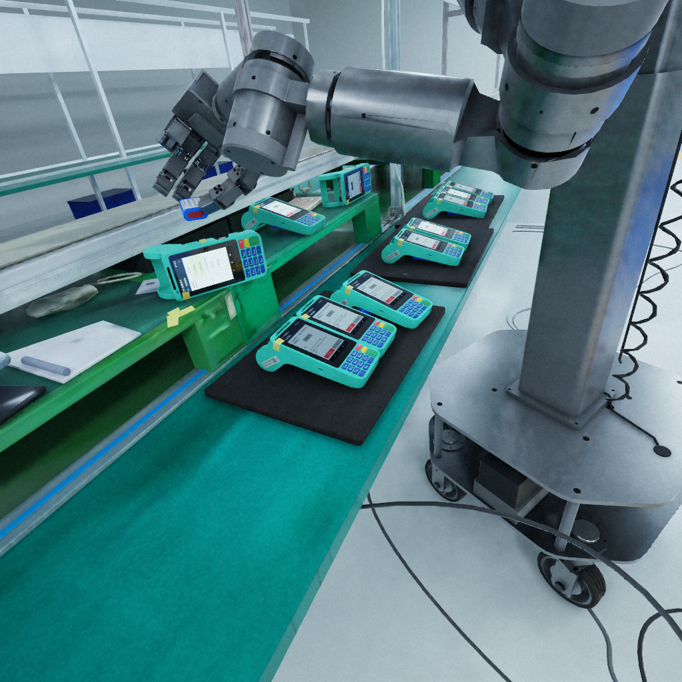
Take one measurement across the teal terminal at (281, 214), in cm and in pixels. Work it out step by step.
Physical size ~ 16.9 cm
Endpoints: (245, 212), (324, 218)
Size in pixels = sqrt((324 - 245)**2 + (218 - 212)**2) = 79 px
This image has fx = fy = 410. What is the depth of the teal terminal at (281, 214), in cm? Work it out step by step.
Distance = focal length * physical size / size in pixels = 410 * 16.9 / 79 = 87.7 cm
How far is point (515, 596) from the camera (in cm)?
97.1
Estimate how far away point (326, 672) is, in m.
0.883
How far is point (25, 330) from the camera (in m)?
0.582
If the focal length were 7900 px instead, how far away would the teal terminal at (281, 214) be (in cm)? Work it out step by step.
Distance = focal length * physical size / size in pixels = 7900 * 16.9 / 79 = 1690.0 cm
